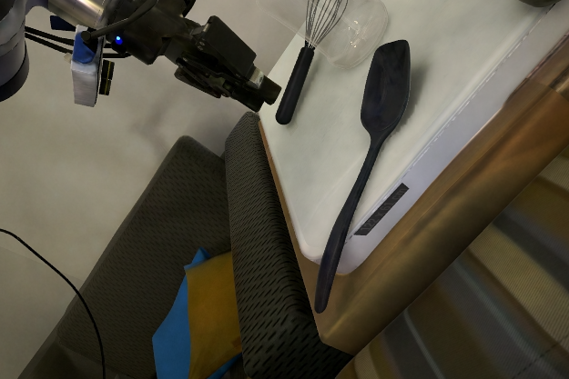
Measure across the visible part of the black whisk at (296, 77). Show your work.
True size ≈ 12.7 cm
Opposite edges: (281, 124), (308, 45)
Apparent size = sqrt((308 - 281)^2 + (124 - 45)^2) = 83 px
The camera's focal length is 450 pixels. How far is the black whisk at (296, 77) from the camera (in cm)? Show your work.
Depth = focal length * true size / apparent size = 450 * 12.7 / 83 = 68.9 cm
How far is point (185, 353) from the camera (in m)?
0.969
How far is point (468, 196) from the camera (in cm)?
34.9
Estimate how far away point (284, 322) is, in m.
0.509
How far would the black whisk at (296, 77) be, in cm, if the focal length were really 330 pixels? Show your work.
Depth = focal length * true size / apparent size = 330 * 12.7 / 83 = 50.5 cm
